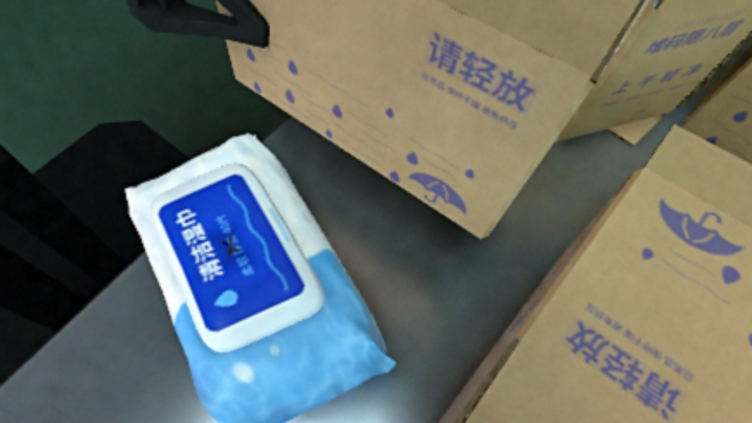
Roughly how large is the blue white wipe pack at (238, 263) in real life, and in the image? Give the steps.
Physical size: about 15.0 cm
Edges: (188, 162), (311, 408)
Size in pixels = sqrt((311 - 188)^2 + (408 - 162)^2) = 275 px
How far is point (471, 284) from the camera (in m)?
0.26
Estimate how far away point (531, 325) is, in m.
0.16
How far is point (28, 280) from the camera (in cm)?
57.4
